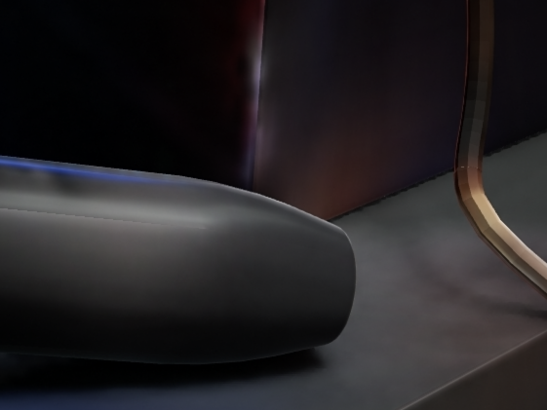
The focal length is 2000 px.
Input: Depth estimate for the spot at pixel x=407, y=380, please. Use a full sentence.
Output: The distance from the camera to the spot at pixel x=407, y=380 is 41.6 centimetres.
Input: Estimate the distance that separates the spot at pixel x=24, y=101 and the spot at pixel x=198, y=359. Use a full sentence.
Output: The estimated distance from the spot at pixel x=198, y=359 to the spot at pixel x=24, y=101 is 13.1 centimetres.
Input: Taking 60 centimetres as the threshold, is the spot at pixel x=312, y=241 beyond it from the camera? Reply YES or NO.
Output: NO.
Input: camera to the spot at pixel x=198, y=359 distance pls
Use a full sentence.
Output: The camera's distance to the spot at pixel x=198, y=359 comes out to 40.5 centimetres.
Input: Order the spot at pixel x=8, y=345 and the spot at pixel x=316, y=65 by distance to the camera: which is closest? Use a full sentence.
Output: Of the spot at pixel x=8, y=345 and the spot at pixel x=316, y=65, the one in front from the camera's view is the spot at pixel x=8, y=345.
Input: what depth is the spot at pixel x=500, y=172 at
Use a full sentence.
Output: The spot at pixel x=500, y=172 is at a depth of 56.3 centimetres.
